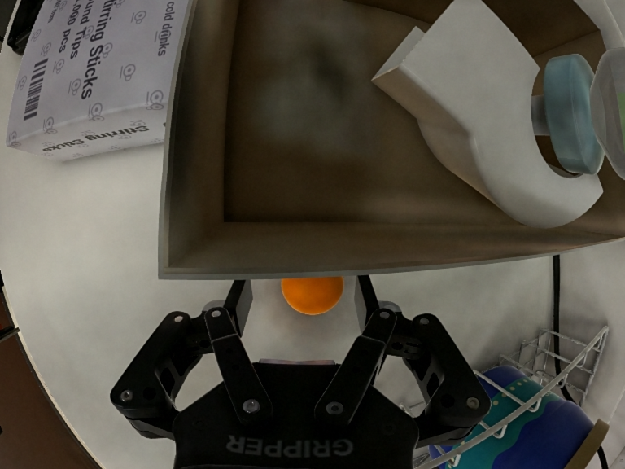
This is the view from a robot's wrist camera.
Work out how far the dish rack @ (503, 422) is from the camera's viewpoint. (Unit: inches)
5.2 inches
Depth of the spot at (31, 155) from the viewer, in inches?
5.4 inches
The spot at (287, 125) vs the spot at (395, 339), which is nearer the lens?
The spot at (395, 339)
